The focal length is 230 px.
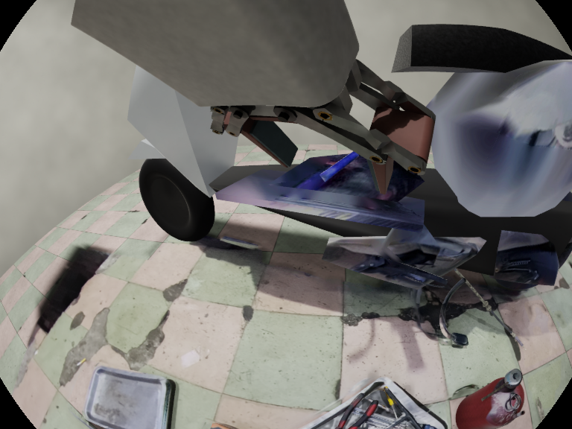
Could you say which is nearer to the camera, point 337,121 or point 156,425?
point 337,121

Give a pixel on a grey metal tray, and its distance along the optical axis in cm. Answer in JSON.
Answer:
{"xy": [116, 396], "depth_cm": 37.7}

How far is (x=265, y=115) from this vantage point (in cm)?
10.8

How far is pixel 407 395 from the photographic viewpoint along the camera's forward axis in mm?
362

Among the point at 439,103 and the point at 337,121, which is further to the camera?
the point at 439,103

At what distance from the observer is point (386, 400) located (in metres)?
0.386

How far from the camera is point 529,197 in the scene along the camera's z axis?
0.896 feet

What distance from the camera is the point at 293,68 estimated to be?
0.052 meters

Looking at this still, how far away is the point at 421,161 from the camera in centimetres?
8.1

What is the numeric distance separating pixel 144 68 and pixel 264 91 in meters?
0.058

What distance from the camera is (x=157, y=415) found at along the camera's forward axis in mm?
361

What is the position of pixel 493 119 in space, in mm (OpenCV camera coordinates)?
(360, -165, 251)

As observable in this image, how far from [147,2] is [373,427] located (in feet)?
2.169

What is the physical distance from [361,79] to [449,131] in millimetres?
466

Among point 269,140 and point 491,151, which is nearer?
point 269,140

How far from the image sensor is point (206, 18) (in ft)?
0.123

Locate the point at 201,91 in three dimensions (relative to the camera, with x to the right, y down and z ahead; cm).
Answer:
(-3.6, -5.3, 8.2)

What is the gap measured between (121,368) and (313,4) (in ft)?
2.750
